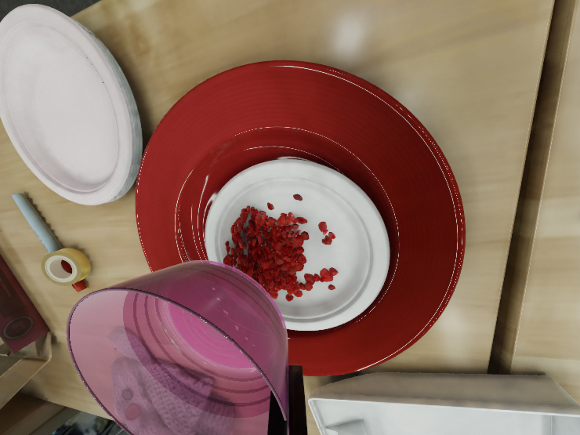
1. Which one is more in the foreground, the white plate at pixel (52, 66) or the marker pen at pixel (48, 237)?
white plate
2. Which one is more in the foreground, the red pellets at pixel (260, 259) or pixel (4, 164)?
red pellets at pixel (260, 259)
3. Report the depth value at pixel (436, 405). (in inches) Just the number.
6.1
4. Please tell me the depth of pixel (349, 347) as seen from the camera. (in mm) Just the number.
166
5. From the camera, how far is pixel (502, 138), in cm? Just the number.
12.0
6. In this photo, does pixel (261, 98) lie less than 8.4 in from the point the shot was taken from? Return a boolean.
true
